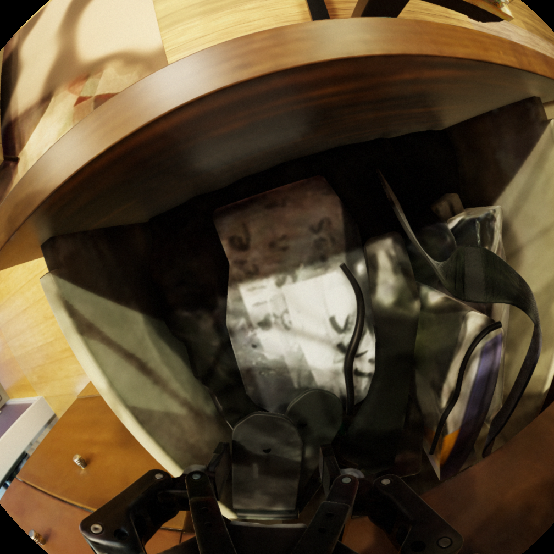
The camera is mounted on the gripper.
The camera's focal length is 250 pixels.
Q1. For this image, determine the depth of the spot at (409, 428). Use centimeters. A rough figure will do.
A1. about 15 cm

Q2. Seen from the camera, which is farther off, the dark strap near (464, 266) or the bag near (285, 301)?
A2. the bag

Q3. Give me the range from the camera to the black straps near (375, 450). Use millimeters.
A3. about 141 mm

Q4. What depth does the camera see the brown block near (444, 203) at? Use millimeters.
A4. about 157 mm

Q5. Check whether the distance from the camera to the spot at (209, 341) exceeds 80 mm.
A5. yes

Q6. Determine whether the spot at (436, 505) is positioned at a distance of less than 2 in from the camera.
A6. no

